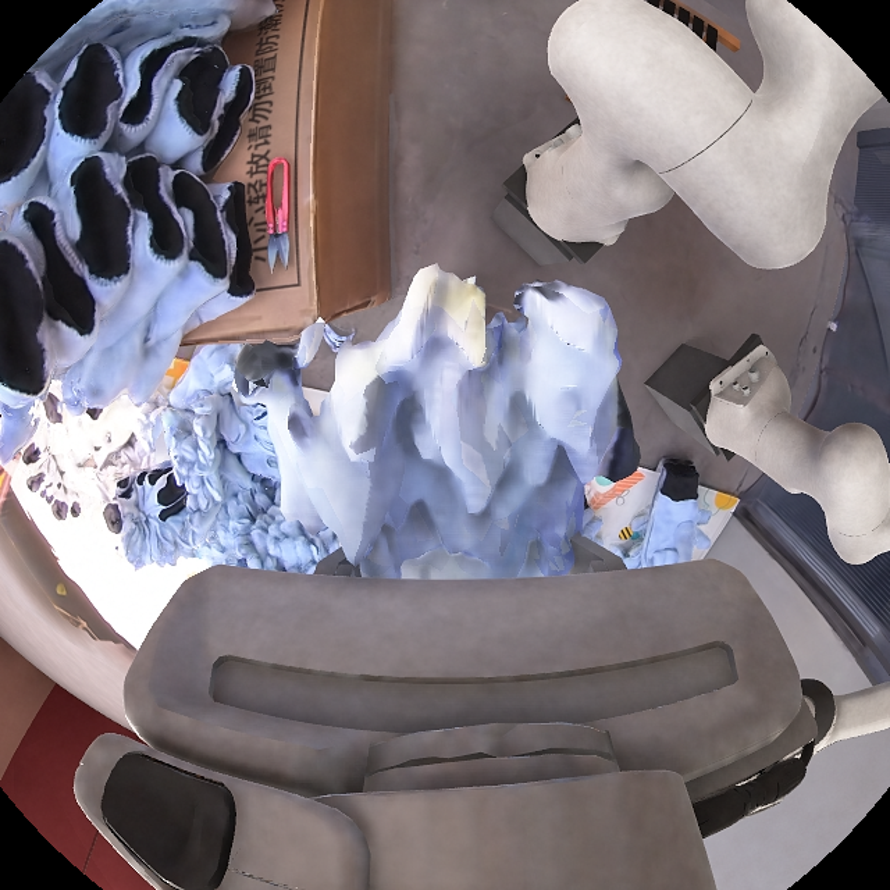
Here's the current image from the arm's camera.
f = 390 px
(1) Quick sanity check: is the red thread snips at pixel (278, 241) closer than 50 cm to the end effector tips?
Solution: Yes.
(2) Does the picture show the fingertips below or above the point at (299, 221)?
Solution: Below.
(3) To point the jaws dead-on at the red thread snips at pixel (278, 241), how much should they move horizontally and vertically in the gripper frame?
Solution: 15.1 cm left and 15.0 cm up.
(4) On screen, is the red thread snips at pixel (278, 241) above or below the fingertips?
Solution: Above.
